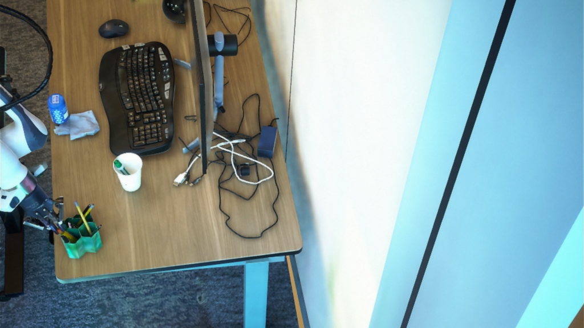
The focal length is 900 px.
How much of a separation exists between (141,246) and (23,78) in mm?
1663

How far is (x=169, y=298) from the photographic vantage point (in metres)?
3.44

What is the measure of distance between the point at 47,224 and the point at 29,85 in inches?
64.56

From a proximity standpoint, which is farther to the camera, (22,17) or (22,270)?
(22,270)

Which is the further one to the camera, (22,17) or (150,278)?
(150,278)

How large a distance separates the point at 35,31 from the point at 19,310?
57.29 inches

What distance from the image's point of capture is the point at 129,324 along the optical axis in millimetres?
3369

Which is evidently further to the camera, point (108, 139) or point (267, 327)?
point (267, 327)

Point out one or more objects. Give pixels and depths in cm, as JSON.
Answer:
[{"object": "cloth", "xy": [73, 124], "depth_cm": 296.8}, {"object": "black keyboard", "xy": [149, 123], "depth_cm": 293.9}, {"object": "blue gum bottle", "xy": [54, 101], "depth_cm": 290.3}, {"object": "dark rectangular box", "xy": [268, 149], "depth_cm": 290.0}, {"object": "large black monitor", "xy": [198, 66], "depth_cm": 246.7}, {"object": "cable", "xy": [228, 142], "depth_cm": 288.4}]

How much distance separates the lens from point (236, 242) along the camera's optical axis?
107.83 inches

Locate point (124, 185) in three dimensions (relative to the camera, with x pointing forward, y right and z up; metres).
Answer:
(2.807, -0.524, -0.069)

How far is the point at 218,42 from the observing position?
2.77 meters

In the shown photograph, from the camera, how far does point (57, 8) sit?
3.29m

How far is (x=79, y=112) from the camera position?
9.866 feet

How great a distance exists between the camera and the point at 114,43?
3.20m

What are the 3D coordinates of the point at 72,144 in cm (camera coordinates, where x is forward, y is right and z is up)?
(292.8, -71.6, 6.4)

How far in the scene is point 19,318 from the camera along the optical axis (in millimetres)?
3364

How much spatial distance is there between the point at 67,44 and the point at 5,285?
0.93m
